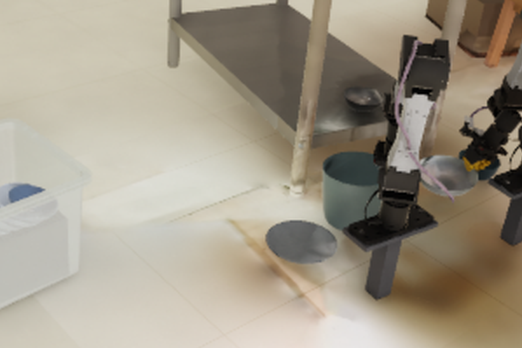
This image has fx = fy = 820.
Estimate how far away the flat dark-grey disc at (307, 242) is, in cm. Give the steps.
Real size ≈ 18.1 cm
Edge pixels: (265, 242), (336, 242)
Size in pixels = 336 - 265 = 71 px
Depth = focal length · real size / size in pixels = 820 · 18.1 / 71 = 209.0 cm
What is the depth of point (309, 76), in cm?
205.2
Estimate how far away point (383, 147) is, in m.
1.993
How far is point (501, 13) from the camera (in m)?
3.017
